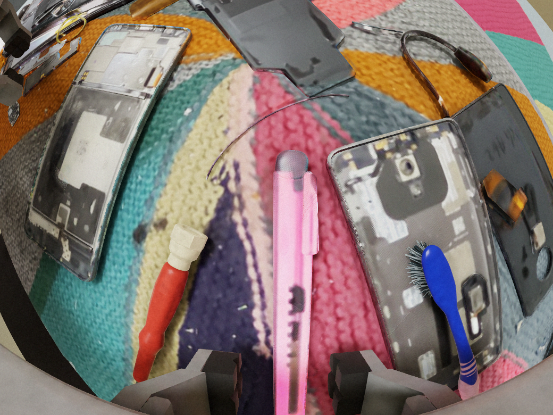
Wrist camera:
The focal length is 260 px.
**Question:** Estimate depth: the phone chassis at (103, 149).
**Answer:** The phone chassis at (103, 149) sits about 11.3 cm away.

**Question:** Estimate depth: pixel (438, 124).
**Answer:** Pixel (438, 124) sits about 10.9 cm away.

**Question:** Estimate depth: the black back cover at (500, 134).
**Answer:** The black back cover at (500, 134) sits about 11.3 cm away.

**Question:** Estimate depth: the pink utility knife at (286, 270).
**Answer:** The pink utility knife at (286, 270) sits about 10.4 cm away.

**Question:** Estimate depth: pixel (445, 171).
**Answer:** Pixel (445, 171) sits about 10.8 cm away.

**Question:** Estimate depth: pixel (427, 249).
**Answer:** Pixel (427, 249) sits about 9.2 cm away.

